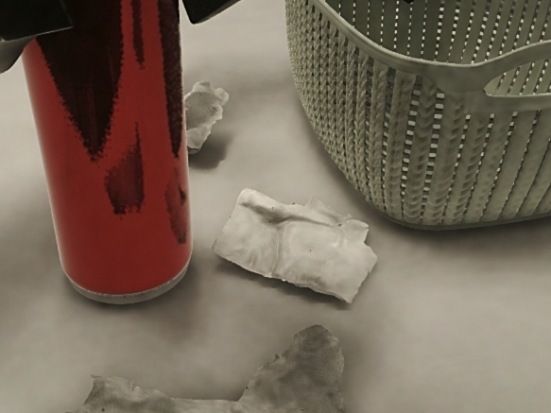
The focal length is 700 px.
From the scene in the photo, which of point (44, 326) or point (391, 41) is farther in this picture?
point (391, 41)

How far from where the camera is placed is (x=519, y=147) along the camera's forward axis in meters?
0.303

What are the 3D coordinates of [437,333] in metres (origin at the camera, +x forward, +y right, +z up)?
(0.283, 0.066, -0.051)

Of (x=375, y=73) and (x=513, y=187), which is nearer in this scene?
(x=375, y=73)

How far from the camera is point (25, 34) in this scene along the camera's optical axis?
0.165m

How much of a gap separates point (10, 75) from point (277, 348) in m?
0.310

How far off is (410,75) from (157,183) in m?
0.110

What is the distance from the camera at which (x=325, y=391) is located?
9.08 inches

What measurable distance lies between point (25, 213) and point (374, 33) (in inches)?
10.30

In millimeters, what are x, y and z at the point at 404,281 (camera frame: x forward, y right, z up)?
(309, 57, -33)

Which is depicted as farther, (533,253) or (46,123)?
(533,253)

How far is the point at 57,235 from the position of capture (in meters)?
0.286

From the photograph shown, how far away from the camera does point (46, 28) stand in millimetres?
168

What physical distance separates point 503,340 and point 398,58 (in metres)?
0.121

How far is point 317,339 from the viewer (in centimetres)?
23.0

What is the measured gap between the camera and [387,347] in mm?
276

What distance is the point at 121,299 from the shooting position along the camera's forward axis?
0.953 feet
